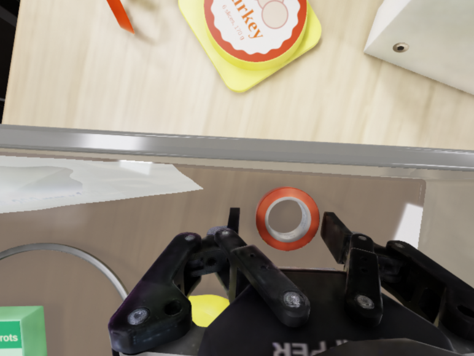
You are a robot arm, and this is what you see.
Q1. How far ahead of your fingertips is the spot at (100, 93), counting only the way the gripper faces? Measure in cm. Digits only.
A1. 4.7

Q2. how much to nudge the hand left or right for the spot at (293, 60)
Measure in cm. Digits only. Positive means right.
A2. 1.5

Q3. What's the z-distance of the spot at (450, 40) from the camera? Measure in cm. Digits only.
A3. 14.5

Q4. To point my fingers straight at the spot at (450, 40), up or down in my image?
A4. up

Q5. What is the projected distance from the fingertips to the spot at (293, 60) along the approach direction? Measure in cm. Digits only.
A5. 5.1

